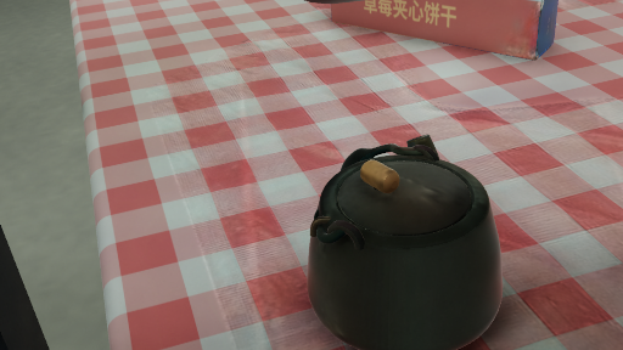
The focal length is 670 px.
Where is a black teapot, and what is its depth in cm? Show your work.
Pixel: (344, 284)
Opposite edges: (310, 241), (498, 241)
Apparent size = 498 - 310 = 188 px
Physical size ≈ 8.3 cm
Depth = focal length · physical size / apparent size = 670 · 8.3 / 188 = 29.6 cm
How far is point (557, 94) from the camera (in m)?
0.501
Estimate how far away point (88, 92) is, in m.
0.564
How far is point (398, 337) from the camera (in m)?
0.284
